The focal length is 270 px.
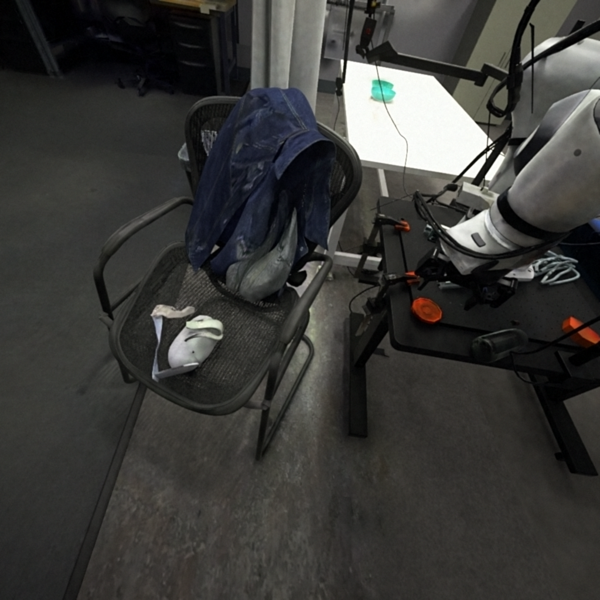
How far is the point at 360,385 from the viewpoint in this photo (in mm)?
1171

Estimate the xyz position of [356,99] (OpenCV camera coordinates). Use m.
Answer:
(0.322, -1.139, 1.565)

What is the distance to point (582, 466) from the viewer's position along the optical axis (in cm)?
107.6

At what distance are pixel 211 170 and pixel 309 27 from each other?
90.2 cm

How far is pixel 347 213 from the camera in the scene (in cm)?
215.6

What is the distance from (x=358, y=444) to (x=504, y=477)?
600 millimetres

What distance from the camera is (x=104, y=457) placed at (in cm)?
98.6

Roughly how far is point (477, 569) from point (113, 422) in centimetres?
138.7

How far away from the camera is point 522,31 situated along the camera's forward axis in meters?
0.308

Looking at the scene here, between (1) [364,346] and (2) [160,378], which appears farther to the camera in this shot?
(1) [364,346]

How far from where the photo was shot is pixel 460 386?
52.71 inches

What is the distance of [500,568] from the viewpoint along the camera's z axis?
3.055ft

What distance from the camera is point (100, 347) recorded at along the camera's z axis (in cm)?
123.8

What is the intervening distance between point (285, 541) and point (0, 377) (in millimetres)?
1274

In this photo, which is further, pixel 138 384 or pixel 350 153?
pixel 138 384

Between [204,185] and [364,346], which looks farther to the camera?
[364,346]

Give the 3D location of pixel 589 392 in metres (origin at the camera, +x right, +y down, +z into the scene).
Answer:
(1.480, 0.475, 1.407)
